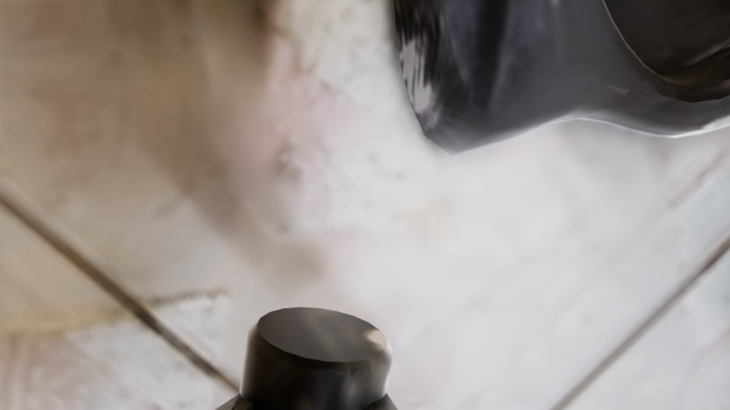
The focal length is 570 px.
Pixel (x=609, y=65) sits 17.9cm from the camera.
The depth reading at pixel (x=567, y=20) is 17.3cm.
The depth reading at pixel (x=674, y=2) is 21.4cm.
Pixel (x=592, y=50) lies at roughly 17.7cm from the camera.
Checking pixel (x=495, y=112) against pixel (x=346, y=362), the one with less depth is pixel (x=346, y=362).
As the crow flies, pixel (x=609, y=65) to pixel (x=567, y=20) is 2.0cm.
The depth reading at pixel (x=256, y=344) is 11.4cm.
